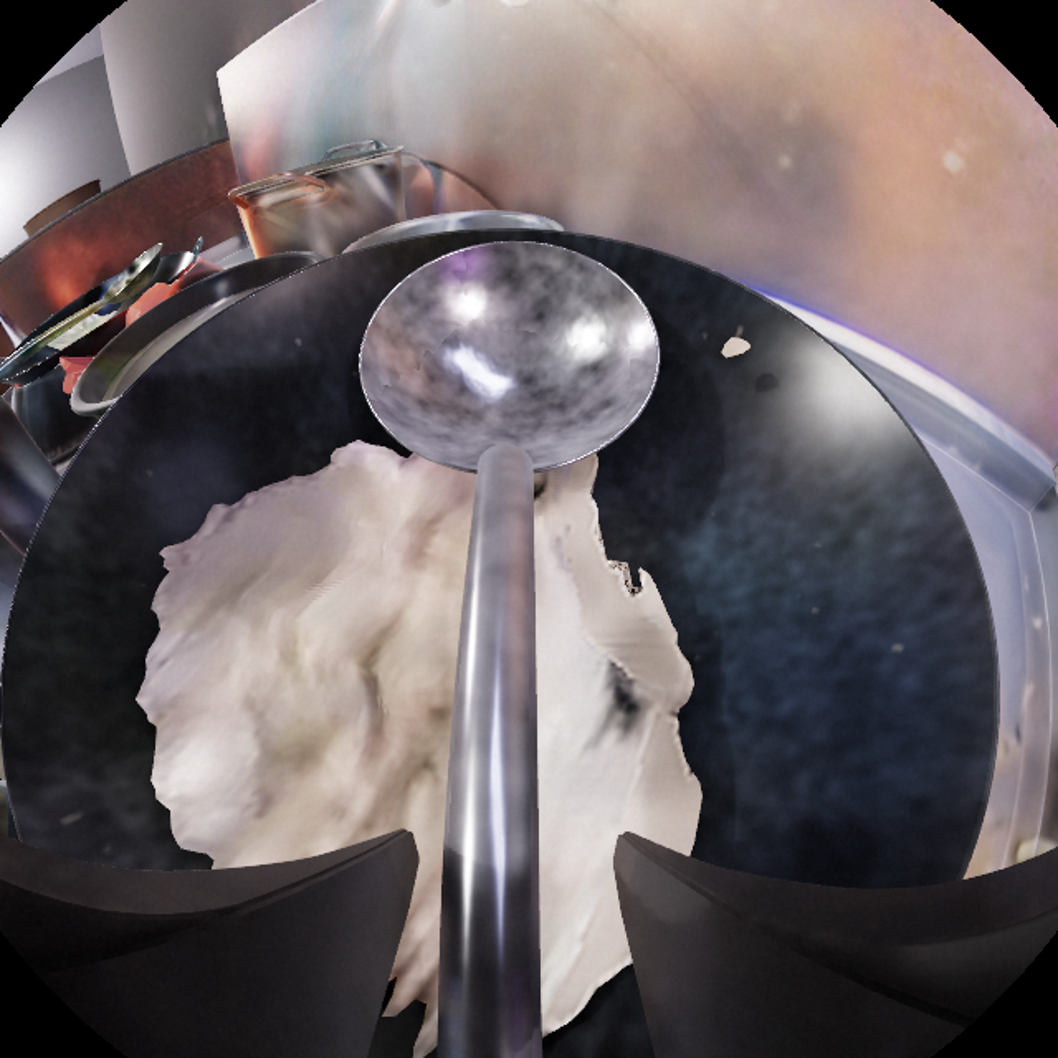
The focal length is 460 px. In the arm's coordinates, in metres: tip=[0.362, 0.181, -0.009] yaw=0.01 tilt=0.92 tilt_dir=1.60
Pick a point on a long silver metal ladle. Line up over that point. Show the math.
Long silver metal ladle: at (513, 409)
Where the gripper would land: (516, 848)
Offset right in the image ≈ -0.004 m
Offset up in the image ≈ 0.174 m
Image right, in the arm's axes = (cos(yaw), sin(yaw)) = (cos(0.01), sin(0.01)) = (1.000, 0.010)
Image up, in the arm's axes = (-sin(yaw), cos(yaw)) = (-0.010, 1.000)
Move = offset right × image right + offset up × image up = -0.004 × (1.000, 0.010) + 0.174 × (-0.010, 1.000) = (-0.006, 0.174) m
New position = tip + move = (0.362, 0.181) + (-0.006, 0.174) = (0.356, 0.355) m
Length of the move = √((-0.006)² + 0.174²) = 0.174 m
Already lined up (within 0.02 m)? 0.174 ≥ 0.02, so no
